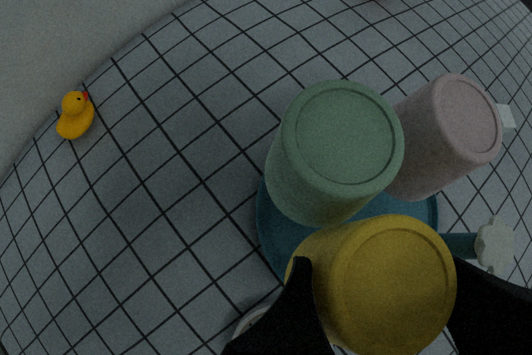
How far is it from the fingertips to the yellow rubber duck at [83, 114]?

30.2 cm

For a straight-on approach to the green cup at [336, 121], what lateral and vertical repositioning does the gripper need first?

1.9 cm left and 6.3 cm up

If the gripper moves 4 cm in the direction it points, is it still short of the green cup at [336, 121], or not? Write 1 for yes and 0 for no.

0

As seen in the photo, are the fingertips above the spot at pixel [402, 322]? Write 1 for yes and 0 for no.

1

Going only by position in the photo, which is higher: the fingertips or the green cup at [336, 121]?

the green cup at [336, 121]

